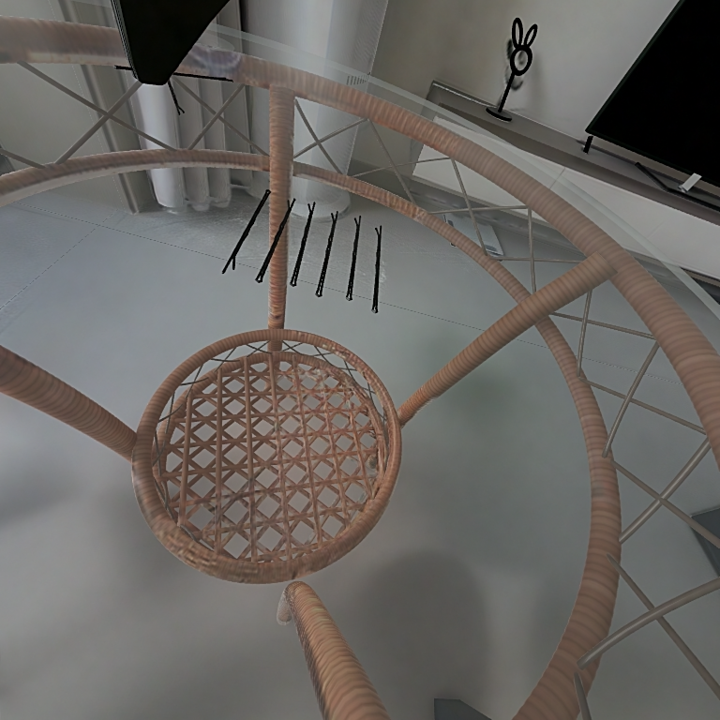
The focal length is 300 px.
Depth estimate for the surface at (708,66), please.
=> I'd say 86.5 centimetres.
Tell me which of the surface at (630,146) and the black bunny-shaped ornament at (527,48) sits nearer to the lens.
=> The black bunny-shaped ornament at (527,48) is nearer the lens.
How far from the black bunny-shaped ornament at (527,48) is the surface at (702,39)?
=> About 45.9 centimetres.
For this image, determine the depth of the surface at (702,39).
=> The camera is 82.7 centimetres from the surface at (702,39).
